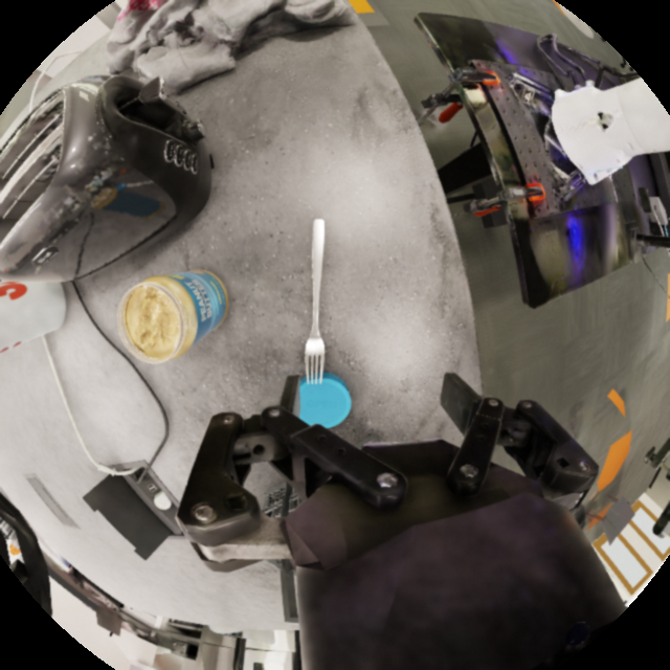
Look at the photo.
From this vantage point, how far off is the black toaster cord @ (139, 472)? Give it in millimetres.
about 376 mm

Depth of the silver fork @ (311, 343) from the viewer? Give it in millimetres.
about 321 mm

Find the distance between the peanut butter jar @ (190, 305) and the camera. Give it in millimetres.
about 202 mm

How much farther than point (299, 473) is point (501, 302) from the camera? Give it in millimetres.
about 1252 mm

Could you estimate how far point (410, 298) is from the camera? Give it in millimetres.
about 319 mm

